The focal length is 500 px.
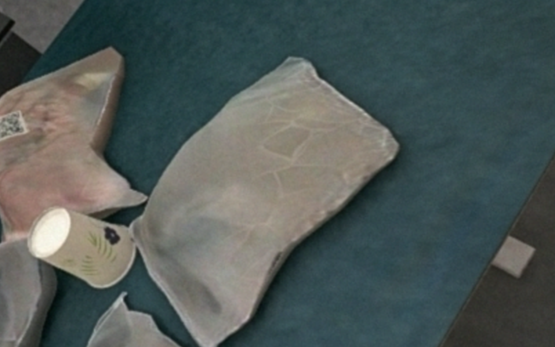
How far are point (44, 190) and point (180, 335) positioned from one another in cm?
24.2

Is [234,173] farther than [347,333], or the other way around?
[234,173]

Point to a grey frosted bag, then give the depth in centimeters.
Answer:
(210,264), 47.3 centimeters

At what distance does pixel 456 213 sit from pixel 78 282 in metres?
0.42

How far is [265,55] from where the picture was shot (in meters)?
0.61

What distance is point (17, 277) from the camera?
57.0cm

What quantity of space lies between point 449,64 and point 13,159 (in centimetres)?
50.6

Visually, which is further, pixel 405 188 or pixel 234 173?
pixel 234 173

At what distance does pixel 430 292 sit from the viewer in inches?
15.80

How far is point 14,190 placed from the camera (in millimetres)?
612

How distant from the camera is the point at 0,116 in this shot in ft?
2.22

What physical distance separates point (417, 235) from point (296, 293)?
0.405 ft

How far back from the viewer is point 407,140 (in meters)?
0.47

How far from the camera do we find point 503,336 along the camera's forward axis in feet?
3.24

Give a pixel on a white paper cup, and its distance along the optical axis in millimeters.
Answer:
(104, 260), 532 millimeters

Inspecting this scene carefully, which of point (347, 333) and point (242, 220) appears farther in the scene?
point (242, 220)

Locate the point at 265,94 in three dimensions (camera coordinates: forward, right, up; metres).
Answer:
(0.534, -0.010, 0.079)

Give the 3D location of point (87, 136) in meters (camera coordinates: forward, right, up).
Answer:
(0.641, -0.224, 0.041)

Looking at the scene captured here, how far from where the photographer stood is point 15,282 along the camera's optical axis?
0.57m
